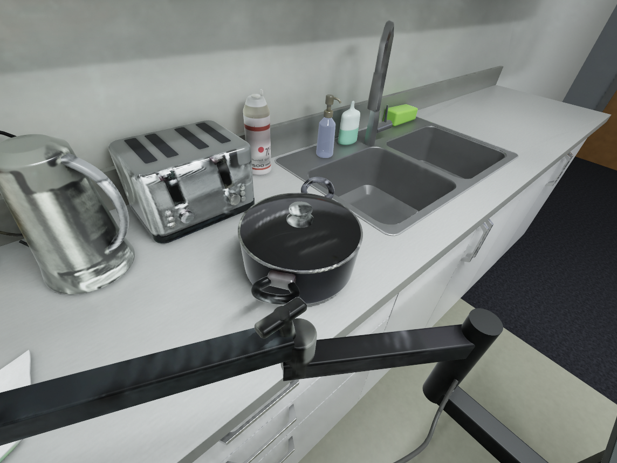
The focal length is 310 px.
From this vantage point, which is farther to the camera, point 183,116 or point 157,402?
point 183,116

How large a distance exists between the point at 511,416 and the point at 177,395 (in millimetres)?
1496

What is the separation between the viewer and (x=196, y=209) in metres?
0.728

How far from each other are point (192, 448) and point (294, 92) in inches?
38.03

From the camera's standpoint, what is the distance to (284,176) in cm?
99.0

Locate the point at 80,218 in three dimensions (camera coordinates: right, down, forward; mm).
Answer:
(-395, -22, 544)

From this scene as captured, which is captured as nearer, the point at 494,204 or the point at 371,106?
the point at 494,204

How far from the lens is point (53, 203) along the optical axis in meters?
0.506

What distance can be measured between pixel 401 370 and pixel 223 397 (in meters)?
1.230

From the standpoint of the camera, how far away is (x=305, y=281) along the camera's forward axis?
550 millimetres

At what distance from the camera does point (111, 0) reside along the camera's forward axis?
626mm

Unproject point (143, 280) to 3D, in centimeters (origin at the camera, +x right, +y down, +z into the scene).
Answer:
(-33.7, 10.1, 63.7)

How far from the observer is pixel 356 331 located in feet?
2.448

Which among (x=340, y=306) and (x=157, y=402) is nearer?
(x=157, y=402)

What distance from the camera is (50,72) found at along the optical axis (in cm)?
61.8

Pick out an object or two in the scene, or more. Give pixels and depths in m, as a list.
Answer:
- drawer (283,453): 0.884 m
- black pot (337,278): 0.580 m
- toaster (172,193): 0.666 m
- steel kettle (44,212): 0.506 m
- soap dispenser (325,146): 1.063 m
- bottle (258,129): 0.888 m

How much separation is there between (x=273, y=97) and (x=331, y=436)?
128.6cm

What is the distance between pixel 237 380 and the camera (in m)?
0.493
